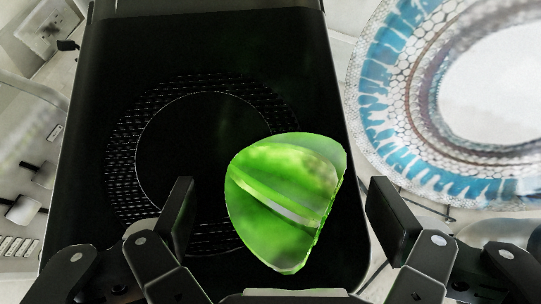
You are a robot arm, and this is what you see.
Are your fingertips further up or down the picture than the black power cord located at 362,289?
up
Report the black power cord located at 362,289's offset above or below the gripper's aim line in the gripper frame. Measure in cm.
29 cm down
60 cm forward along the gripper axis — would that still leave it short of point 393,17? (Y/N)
N
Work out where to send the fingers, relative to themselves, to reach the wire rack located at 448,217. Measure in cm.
29 cm to the right, then 23 cm down, then 22 cm forward
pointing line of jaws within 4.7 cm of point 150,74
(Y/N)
N
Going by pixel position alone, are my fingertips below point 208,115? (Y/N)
Y
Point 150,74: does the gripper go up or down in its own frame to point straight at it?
up
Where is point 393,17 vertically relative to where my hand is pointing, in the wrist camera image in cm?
6 cm up
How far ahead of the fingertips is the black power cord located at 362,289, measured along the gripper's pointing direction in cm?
around 13 cm
